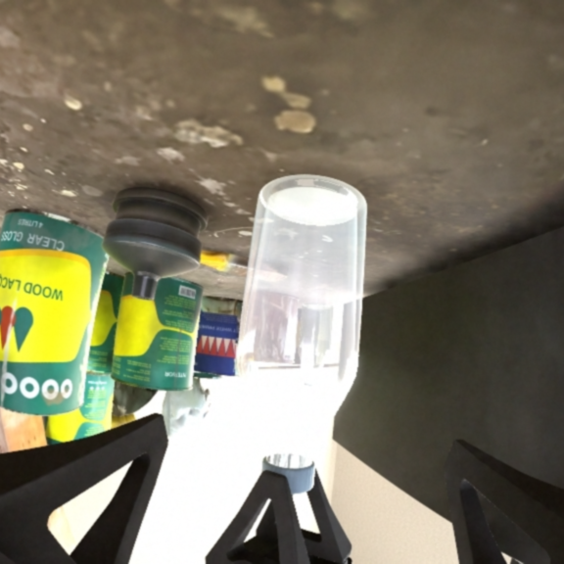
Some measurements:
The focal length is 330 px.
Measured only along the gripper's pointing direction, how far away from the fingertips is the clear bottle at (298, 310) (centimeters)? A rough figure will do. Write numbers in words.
seven centimetres
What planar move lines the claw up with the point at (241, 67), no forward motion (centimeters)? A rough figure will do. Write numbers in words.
left three centimetres, up thirteen centimetres
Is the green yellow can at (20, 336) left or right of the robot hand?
left
